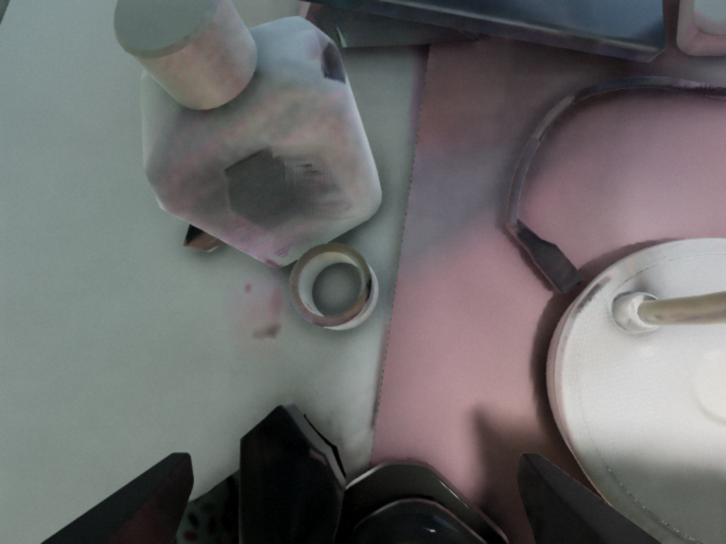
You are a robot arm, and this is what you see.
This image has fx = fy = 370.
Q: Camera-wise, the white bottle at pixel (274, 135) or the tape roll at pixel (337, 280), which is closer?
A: white bottle
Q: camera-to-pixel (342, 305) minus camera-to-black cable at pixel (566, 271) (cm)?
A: 3.2
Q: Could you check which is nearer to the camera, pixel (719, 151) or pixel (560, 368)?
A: pixel (560, 368)
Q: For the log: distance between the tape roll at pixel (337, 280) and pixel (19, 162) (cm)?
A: 21.3
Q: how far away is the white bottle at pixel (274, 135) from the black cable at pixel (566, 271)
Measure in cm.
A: 10.9
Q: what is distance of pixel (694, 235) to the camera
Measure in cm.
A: 14.3
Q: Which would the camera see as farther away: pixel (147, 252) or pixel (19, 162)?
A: pixel (19, 162)
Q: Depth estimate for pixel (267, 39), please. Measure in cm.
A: 9.1
